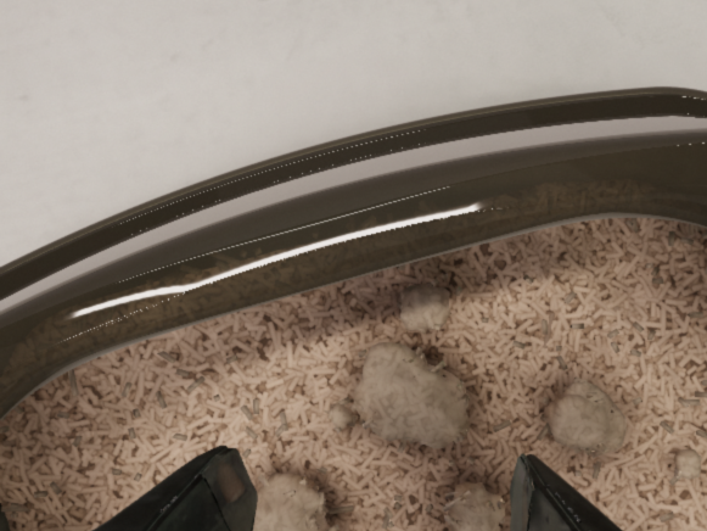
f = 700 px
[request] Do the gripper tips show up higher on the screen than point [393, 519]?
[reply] Yep.
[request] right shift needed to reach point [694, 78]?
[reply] Yep.
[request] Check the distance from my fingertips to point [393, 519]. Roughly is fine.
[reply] About 0.10m.
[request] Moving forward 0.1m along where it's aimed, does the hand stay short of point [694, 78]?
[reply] Yep.
